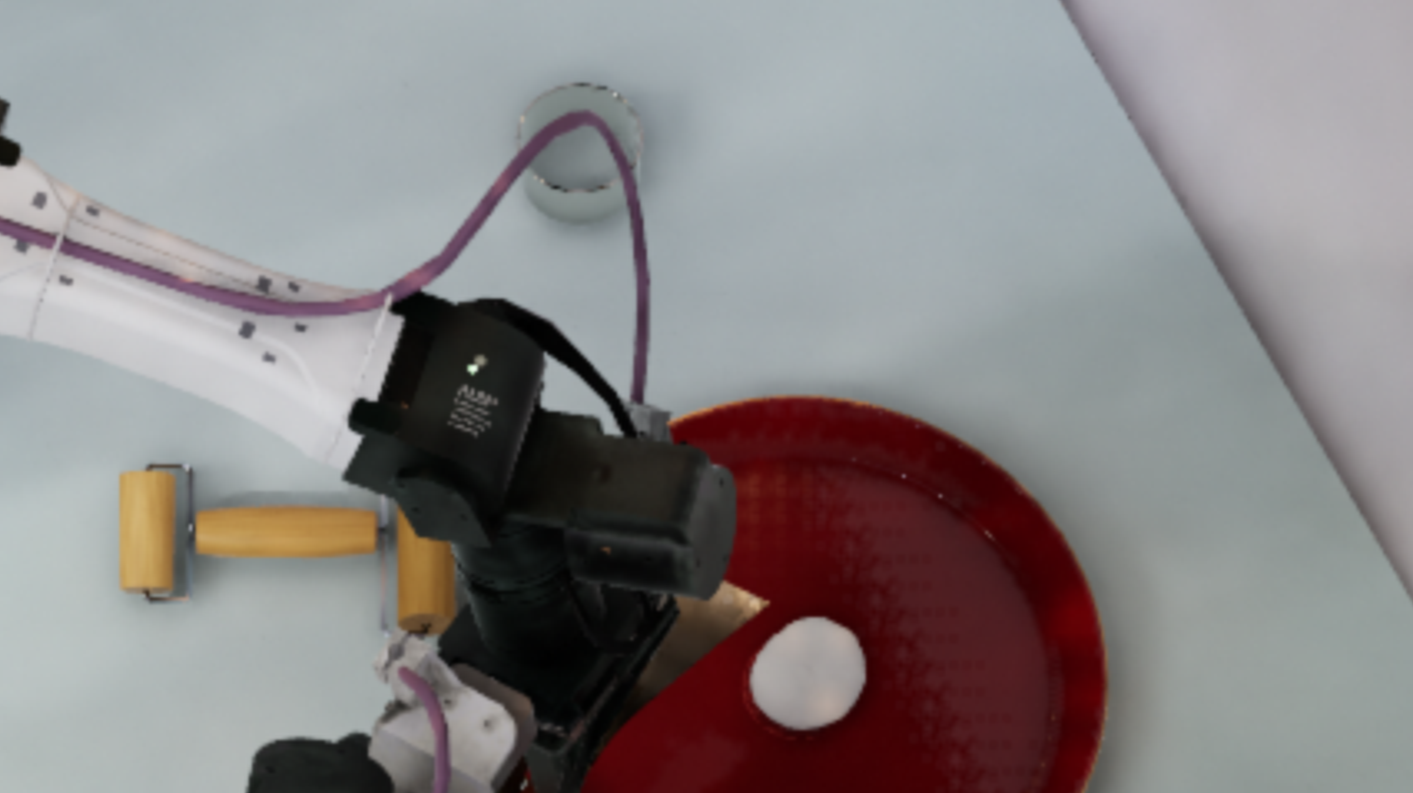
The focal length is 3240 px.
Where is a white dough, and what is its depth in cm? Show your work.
Position in the image: (827, 661)
Opposite edges: (769, 716), (852, 633)
Size in pixels = √((852 − 769)² + (716 − 633)²) = 117 px
Actual size ≈ 6.0 cm
Distance = focal length × actual size ÷ size in pixels = 3240 × 6.0 ÷ 117 = 166.2 cm
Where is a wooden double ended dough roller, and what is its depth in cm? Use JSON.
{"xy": [306, 539], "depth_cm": 165.3}
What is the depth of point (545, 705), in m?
1.432
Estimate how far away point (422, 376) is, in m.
1.302
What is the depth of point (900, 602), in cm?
165.3
